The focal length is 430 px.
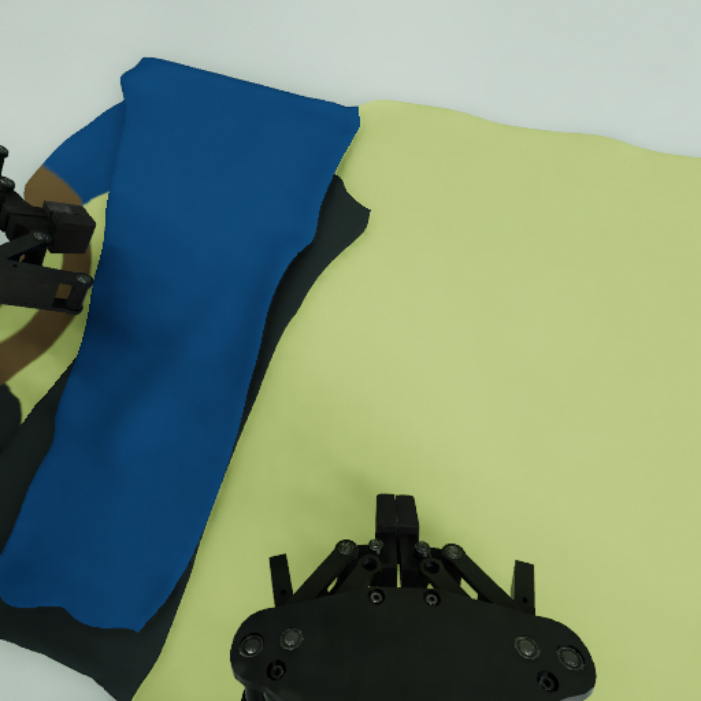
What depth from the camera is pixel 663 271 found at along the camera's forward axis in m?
0.222

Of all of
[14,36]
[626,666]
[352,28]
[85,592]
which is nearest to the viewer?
[626,666]

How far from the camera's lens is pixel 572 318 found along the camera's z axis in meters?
0.223

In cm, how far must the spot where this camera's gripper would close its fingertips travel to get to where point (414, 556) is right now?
3.1

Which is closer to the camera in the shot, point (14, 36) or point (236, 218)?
point (236, 218)

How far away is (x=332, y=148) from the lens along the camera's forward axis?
25.0cm

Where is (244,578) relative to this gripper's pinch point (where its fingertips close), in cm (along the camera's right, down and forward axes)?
(-7.2, 5.4, 4.6)

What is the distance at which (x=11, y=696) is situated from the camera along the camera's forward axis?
22.8 centimetres

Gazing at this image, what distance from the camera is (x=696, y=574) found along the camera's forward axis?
197 millimetres

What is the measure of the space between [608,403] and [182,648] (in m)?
0.248

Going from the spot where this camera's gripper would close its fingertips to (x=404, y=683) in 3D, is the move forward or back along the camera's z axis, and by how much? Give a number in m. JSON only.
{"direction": "back", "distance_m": 0.074}

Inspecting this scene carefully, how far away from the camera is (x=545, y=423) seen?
0.709ft

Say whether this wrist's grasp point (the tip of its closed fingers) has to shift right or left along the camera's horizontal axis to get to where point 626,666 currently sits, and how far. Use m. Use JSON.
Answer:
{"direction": "right", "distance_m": 0.107}

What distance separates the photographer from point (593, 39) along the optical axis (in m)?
0.252

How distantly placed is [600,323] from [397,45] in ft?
0.681

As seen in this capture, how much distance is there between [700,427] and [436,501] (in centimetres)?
13.2

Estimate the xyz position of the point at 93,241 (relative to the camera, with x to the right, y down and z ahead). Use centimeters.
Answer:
(-15.8, -6.7, 26.5)

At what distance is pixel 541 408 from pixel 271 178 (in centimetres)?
19.6

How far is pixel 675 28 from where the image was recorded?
0.247m

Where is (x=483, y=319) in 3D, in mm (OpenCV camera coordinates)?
(71, -16, 229)

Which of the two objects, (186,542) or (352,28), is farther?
(352,28)

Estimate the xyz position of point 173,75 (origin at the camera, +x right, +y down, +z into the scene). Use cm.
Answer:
(-11.2, -17.3, 27.0)

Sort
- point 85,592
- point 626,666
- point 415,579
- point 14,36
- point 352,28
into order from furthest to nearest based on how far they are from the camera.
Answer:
point 14,36
point 352,28
point 85,592
point 626,666
point 415,579

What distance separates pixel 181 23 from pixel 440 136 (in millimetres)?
198

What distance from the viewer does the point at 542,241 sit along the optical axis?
232 millimetres

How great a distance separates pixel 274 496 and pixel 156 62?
0.277 meters
